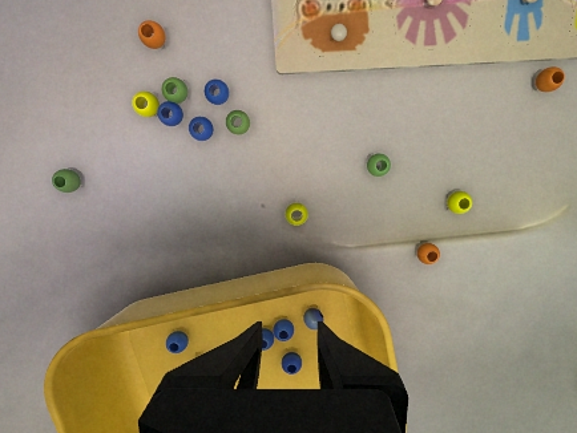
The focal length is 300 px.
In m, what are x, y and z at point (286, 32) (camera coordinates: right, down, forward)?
(-0.001, -0.141, 0.226)

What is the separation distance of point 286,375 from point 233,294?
0.120m

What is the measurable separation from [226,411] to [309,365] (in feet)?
0.725

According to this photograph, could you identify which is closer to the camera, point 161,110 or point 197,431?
point 197,431

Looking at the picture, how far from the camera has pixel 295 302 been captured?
0.896 feet

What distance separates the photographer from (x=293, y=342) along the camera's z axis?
0.281 metres

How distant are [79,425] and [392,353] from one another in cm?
23.3

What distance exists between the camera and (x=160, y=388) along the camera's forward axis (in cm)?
9.3

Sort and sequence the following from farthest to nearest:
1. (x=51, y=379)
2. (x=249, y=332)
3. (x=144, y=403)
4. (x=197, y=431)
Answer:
(x=144, y=403), (x=51, y=379), (x=249, y=332), (x=197, y=431)

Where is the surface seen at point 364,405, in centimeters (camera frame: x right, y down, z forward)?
(2.1, 5.2, 8.4)

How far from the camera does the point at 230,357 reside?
0.365 ft

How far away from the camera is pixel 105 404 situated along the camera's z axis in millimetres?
256

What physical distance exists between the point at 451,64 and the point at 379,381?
0.796 feet

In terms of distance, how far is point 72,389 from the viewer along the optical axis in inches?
9.07

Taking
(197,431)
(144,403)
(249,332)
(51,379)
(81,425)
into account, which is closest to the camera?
(197,431)

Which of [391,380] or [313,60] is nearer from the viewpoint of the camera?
[391,380]

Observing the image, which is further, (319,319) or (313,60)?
(319,319)

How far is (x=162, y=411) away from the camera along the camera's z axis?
86 mm

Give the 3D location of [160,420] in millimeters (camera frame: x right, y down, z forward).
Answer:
(-34, 55, 84)

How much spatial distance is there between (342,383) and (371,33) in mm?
239

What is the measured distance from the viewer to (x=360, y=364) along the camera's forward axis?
0.103 metres

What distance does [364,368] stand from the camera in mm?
99
